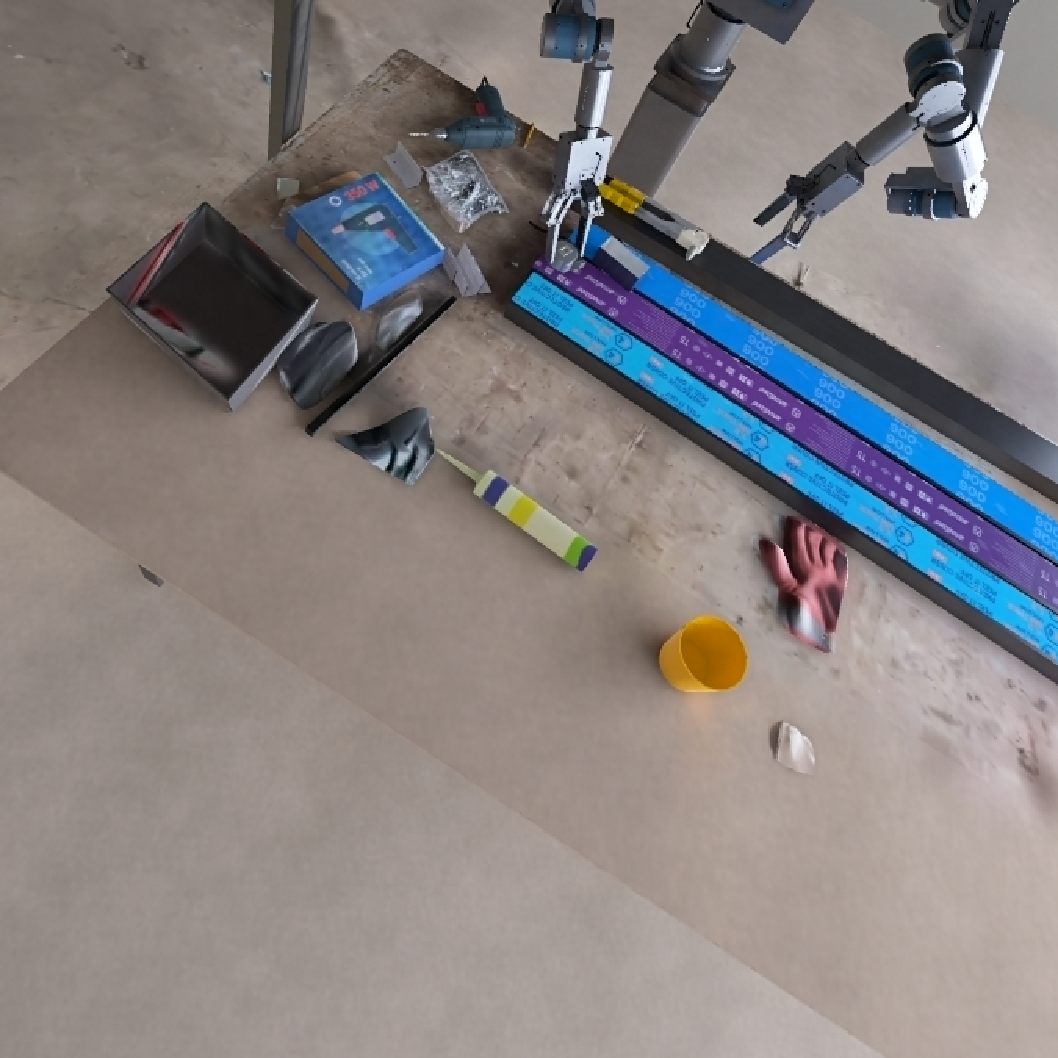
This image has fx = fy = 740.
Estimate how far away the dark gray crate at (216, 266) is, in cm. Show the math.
True span ~ 25.9 cm
Edges: (155, 245), (278, 358)
Span in the image = sqrt((278 - 155)**2 + (358 - 245)**2) = 167 px
Distance = focal length * true span / span in the image = 740 * 25.9 / 167 = 114.8 cm
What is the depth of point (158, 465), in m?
1.094
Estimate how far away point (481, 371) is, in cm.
130.1
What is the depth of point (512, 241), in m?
1.456
